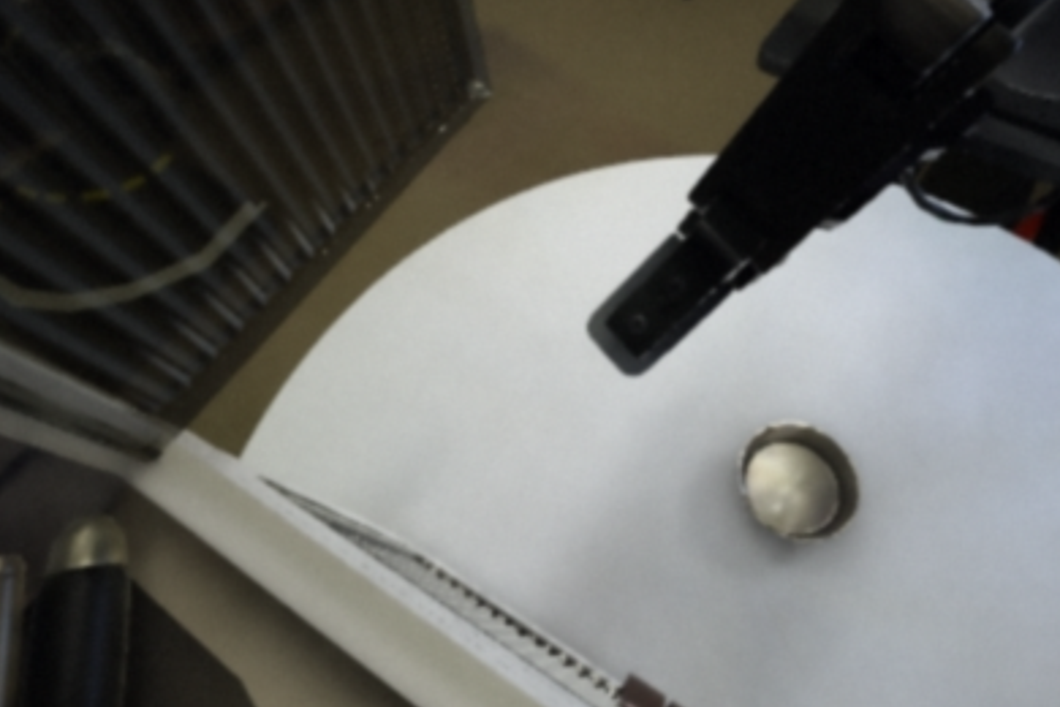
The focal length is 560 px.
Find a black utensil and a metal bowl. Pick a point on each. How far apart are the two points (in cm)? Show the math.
Black utensil: pixel (61, 694), depth ≈ 14.8 cm
Metal bowl: pixel (797, 477), depth ≈ 47.3 cm
Difference across the image ≈ 32.1 cm
Depth difference = 47.3 − 14.8 = 32.5 cm
Straight-line distance = √(difference across the image² + depth difference²) = √(32.1² + 32.5²) = 45.7 cm
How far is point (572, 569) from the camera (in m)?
0.448
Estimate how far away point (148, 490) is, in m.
0.172
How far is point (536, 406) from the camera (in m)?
0.516
